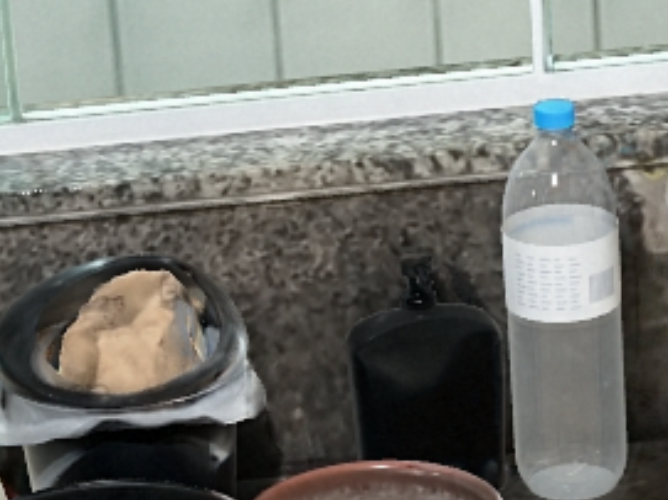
Please report the distance between the lens and the clear water bottle located at x=538, y=208.

approximately 3.36 metres

Please tell me the depth of point x=331, y=439 as seen from the camera.

approximately 3.52 metres

Distance of the clear water bottle located at x=538, y=208 relative to point x=331, y=439?

approximately 0.29 metres

depth of point x=393, y=331

approximately 3.42 metres

depth of point x=35, y=235

approximately 3.43 metres

What's the straight distance from point x=393, y=331 over to point x=649, y=395?

approximately 0.24 metres

